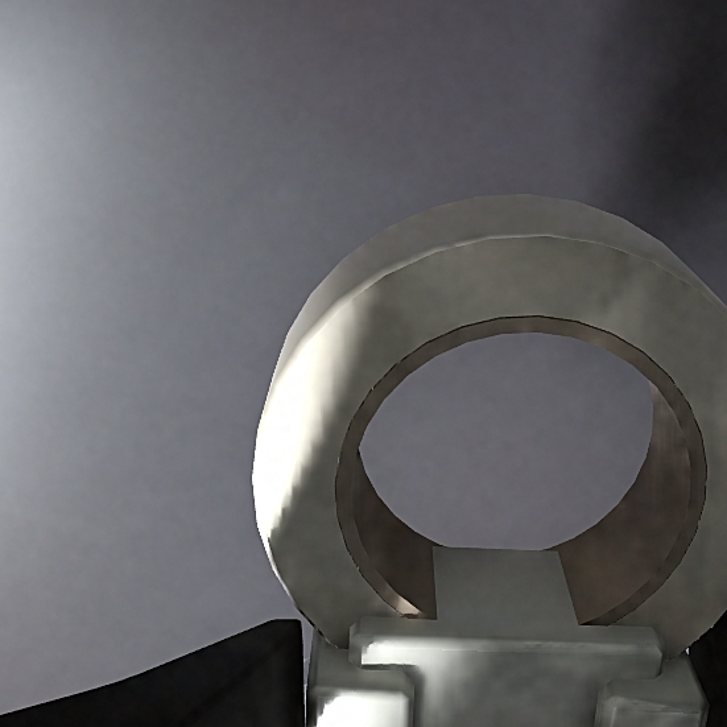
[INFO] far object the off-white ring located at (416, 649) vs point (214, 312): point (214, 312)
[INFO] viewer distance to point (339, 483): 0.078 m
[INFO] depth to point (560, 416): 0.161 m
[INFO] range the off-white ring located at (416, 649) to point (560, 416): 0.086 m
